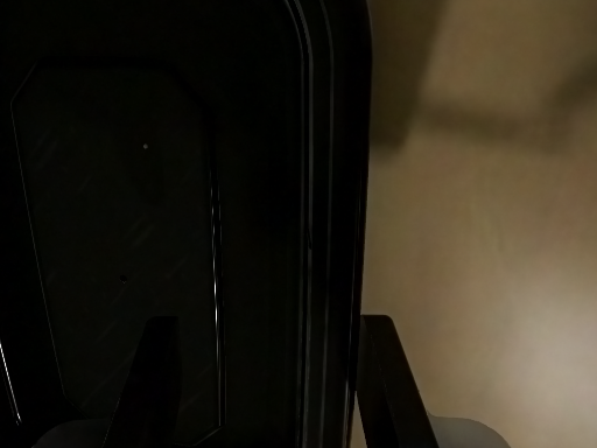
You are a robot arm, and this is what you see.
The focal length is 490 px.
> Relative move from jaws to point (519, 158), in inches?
right by 2.5, up by 1.6, forward by 0.8
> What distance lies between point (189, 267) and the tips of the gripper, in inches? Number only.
1.7
